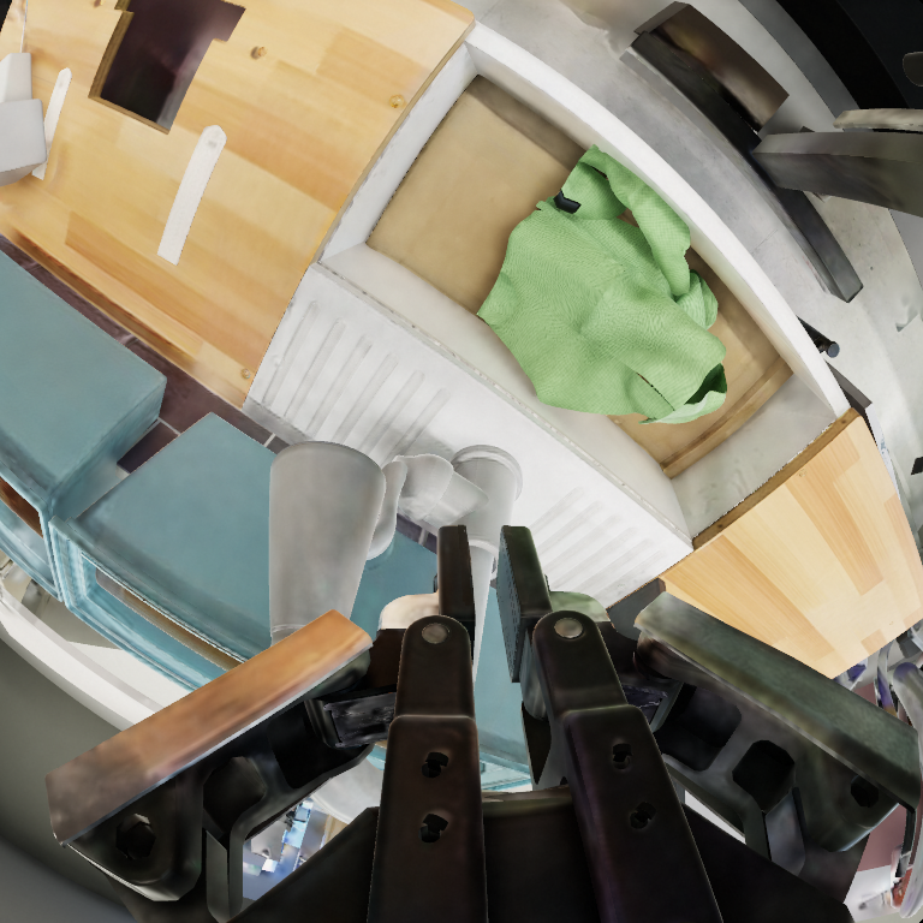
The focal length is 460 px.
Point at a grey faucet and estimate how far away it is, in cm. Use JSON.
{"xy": [344, 502], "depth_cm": 12.7}
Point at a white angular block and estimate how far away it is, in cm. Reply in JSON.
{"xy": [30, 150], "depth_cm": 17.3}
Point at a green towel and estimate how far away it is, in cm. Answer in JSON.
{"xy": [593, 326], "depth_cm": 25.8}
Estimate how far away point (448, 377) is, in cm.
26.0
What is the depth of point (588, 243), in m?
0.26
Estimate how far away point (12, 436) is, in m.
0.14
